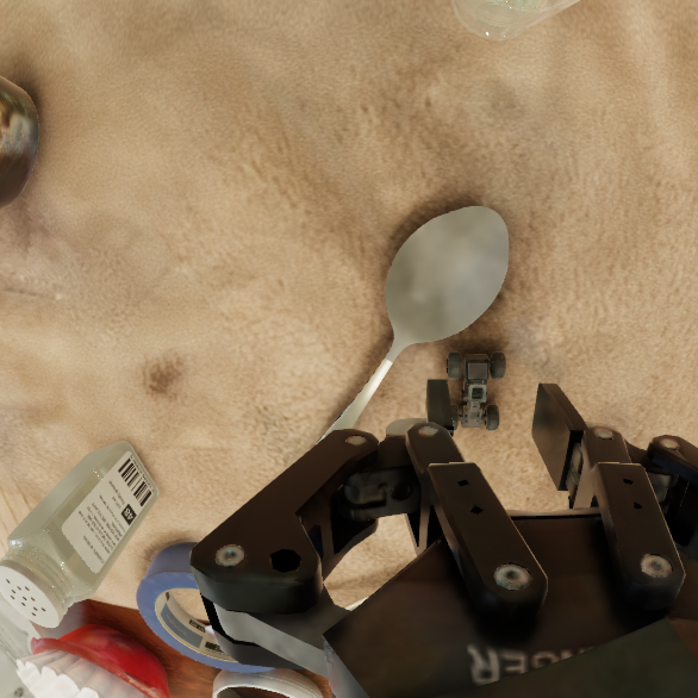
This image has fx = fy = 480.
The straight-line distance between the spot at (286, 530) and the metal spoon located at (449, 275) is 140 mm.
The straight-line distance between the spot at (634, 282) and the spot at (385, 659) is 194 mm.
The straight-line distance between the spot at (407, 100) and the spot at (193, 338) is 144 mm.
